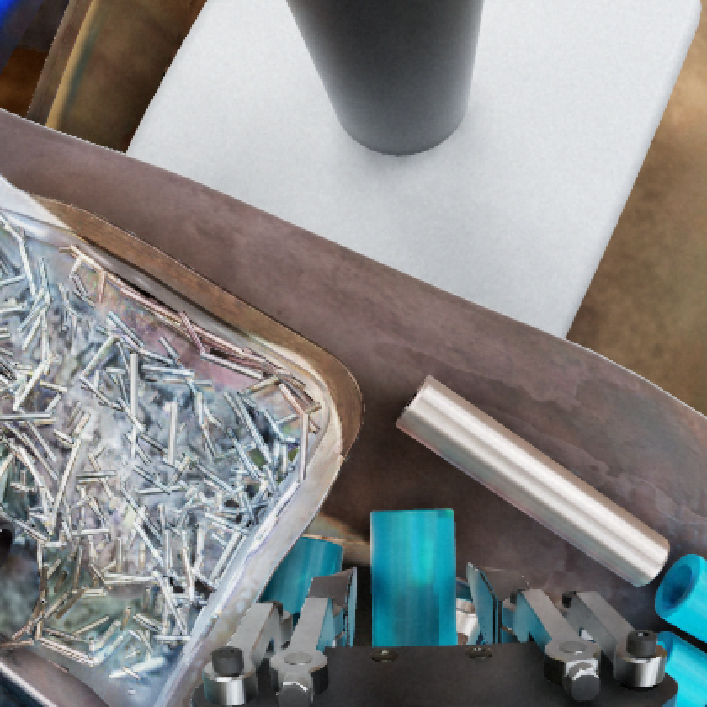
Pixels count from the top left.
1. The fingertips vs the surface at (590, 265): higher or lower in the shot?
Lower
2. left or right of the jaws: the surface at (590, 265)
Right
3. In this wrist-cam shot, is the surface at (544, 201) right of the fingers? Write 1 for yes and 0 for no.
1
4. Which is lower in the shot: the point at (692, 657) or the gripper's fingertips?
The point at (692, 657)
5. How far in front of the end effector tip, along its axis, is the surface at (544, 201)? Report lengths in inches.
Approximately 14.2 inches
